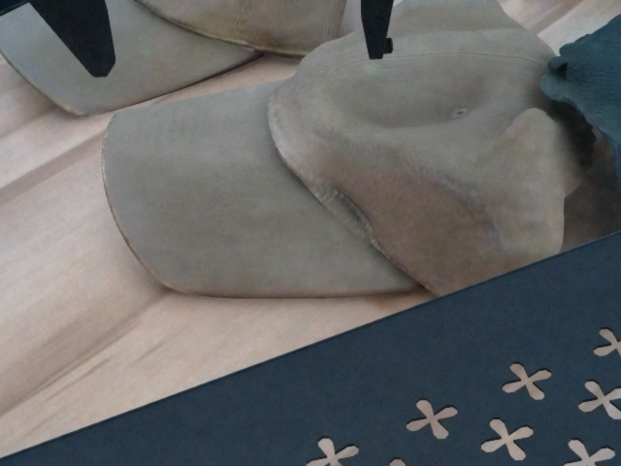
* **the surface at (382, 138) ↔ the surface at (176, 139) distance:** 99 mm
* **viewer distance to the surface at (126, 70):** 497 mm
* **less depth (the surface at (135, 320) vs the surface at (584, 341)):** the surface at (584, 341)
